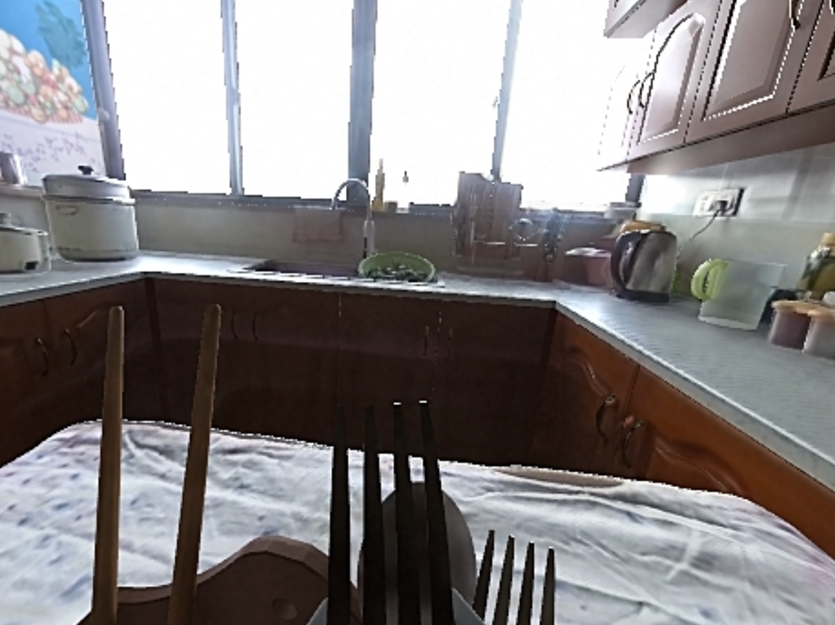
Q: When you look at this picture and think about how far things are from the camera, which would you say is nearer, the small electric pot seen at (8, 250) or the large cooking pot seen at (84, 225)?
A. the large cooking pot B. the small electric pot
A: B
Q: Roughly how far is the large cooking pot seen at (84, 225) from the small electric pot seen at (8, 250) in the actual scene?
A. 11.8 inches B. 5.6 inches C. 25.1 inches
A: A
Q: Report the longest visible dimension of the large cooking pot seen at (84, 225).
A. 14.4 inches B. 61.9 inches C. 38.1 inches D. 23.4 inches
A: A
